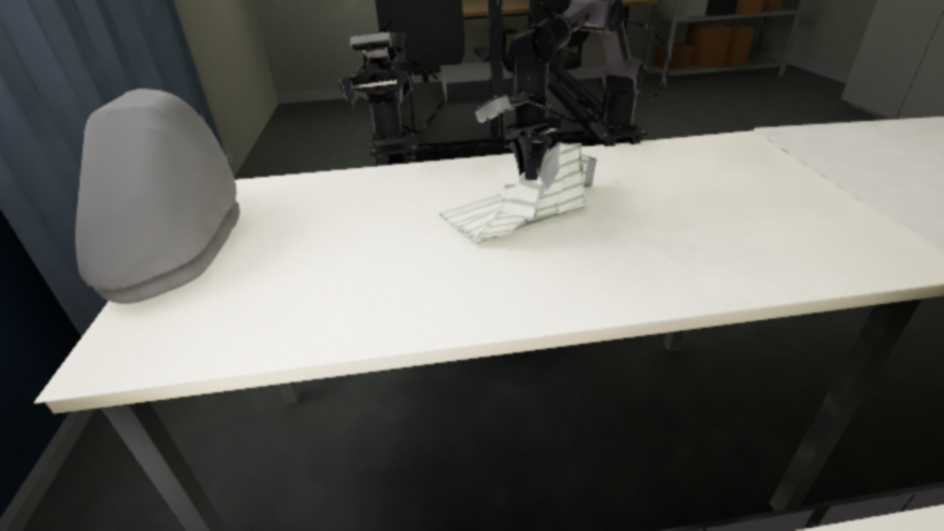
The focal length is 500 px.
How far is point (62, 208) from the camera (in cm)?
147.8
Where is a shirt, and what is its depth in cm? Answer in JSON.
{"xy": [564, 185], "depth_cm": 101.7}
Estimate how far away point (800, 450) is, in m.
1.15
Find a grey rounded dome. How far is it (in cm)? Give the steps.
Location: (161, 238)
Opposite edges: (151, 297), (168, 93)
Apparent span = sqrt((168 - 151)^2 + (297 - 93)^2) = 205 px
True span: about 36.7 cm
Depth = focal length * true span / apparent span = 500 * 36.7 / 205 = 89.5 cm
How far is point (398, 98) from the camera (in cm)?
107.7
